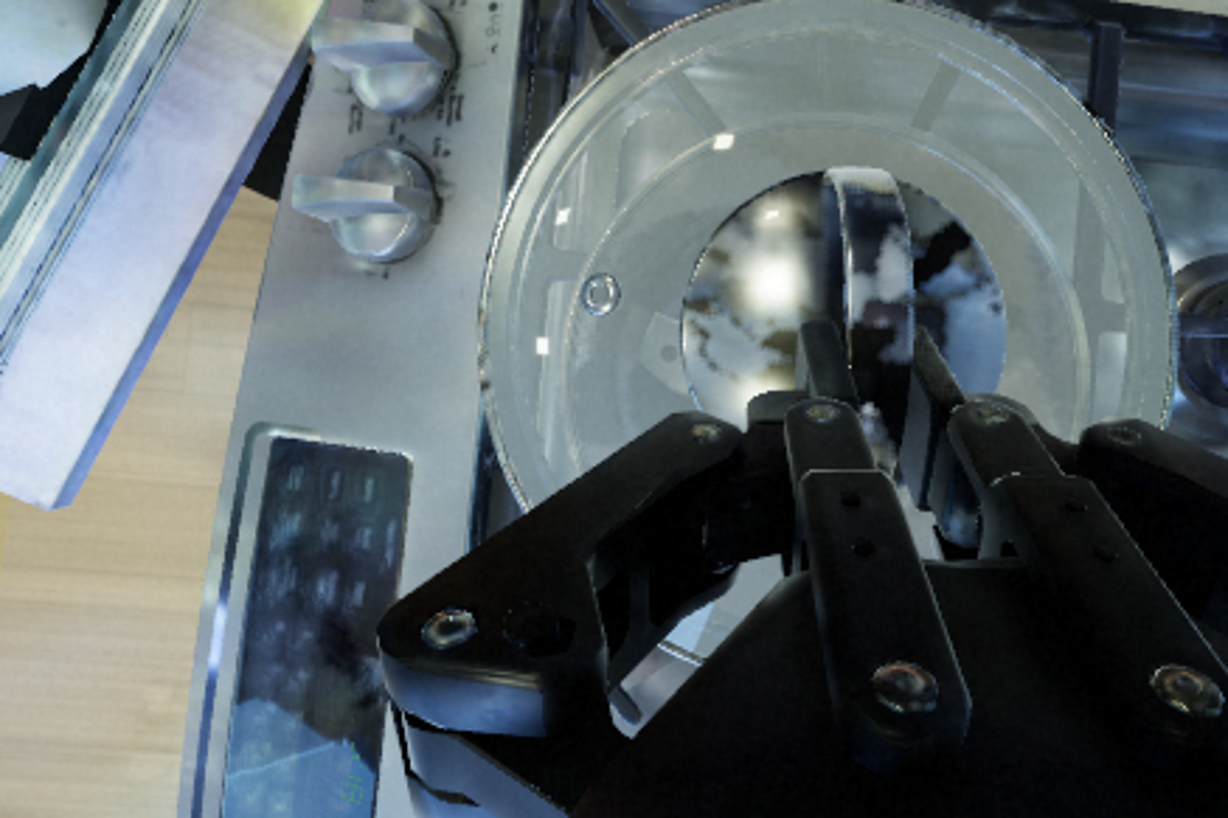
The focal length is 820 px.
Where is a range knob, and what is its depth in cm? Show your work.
Pixel: (372, 226)
Opposite edges: (334, 237), (401, 152)
Size in the image = √((401 − 334)² + (237 − 152)²) = 108 px
Physical size ≈ 5.0 cm
Depth = focal length × physical size / size in the image = 820 × 5.0 / 108 = 38.0 cm
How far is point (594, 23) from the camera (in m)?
0.409
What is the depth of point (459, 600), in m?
0.088
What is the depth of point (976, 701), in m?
0.079
